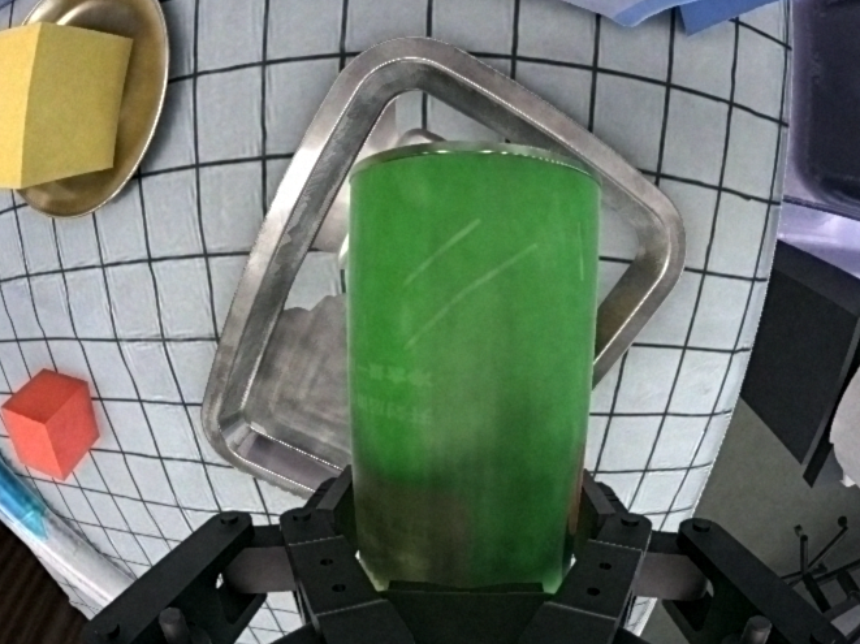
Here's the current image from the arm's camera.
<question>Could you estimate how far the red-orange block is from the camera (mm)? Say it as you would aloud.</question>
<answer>one hundred ninety-two millimetres</answer>
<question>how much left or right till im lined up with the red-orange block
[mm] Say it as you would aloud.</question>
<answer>left: two hundred fifty-seven millimetres</answer>
